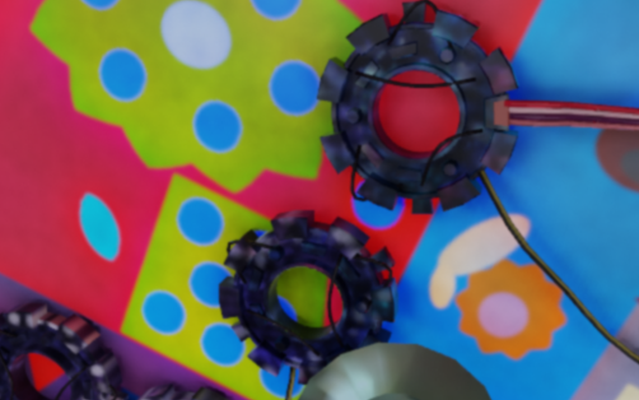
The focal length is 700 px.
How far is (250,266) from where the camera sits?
0.252 m

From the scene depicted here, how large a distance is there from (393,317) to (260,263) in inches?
2.02

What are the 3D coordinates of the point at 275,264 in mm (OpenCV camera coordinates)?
(-15, 23, 250)

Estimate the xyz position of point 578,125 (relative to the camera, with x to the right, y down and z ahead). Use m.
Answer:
(0.077, -0.022, 0.205)

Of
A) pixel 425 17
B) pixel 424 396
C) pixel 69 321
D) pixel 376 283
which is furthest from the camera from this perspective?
pixel 69 321

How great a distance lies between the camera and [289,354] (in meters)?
0.258

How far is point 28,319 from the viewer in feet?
0.914

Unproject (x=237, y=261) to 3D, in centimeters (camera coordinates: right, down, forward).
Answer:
(-2.8, 2.2, 24.8)

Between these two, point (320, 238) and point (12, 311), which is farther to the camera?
point (12, 311)

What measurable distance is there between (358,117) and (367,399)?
87 millimetres

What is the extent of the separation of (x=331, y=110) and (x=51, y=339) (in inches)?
5.78

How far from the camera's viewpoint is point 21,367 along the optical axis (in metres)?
0.297

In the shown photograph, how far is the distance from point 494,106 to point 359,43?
0.045 m

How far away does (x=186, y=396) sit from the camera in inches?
10.90

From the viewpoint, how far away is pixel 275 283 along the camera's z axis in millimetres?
255

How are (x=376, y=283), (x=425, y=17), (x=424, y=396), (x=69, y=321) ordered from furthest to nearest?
(x=69, y=321), (x=376, y=283), (x=425, y=17), (x=424, y=396)

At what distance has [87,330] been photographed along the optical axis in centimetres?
28.0

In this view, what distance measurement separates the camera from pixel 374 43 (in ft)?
0.705

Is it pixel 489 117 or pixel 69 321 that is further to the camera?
pixel 69 321

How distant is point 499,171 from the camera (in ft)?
0.704

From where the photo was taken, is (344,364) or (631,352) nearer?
(344,364)

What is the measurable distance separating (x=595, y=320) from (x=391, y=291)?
6.7 cm

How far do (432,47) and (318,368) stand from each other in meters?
0.118
